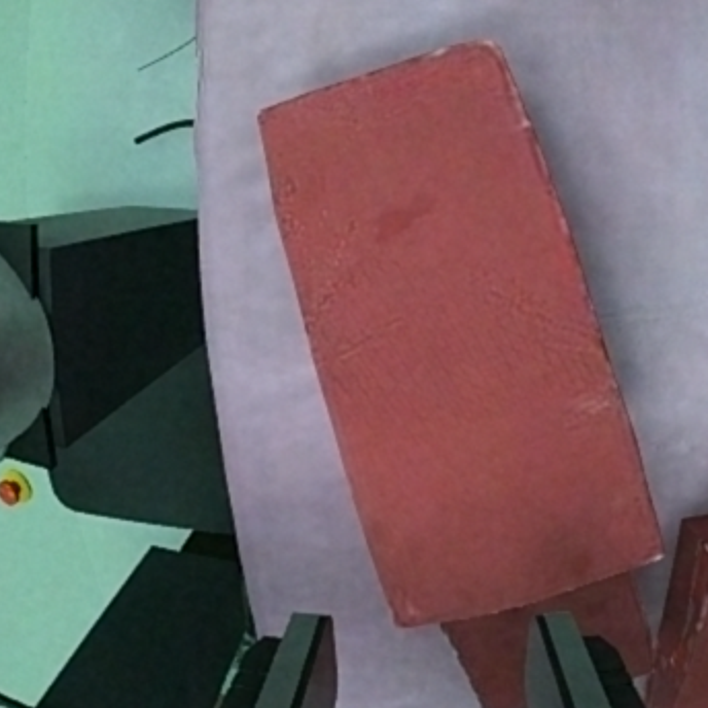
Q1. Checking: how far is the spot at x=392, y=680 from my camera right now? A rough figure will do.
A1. As far as I can tell, the spot at x=392, y=680 is 41 cm from the camera.

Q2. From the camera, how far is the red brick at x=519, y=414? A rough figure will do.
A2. As far as I can tell, the red brick at x=519, y=414 is 22 cm from the camera.

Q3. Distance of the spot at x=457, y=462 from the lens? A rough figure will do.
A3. The distance from the camera to the spot at x=457, y=462 is 23 cm.

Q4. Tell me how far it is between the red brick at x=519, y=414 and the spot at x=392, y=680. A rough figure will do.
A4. The distance from the red brick at x=519, y=414 to the spot at x=392, y=680 is 29 cm.

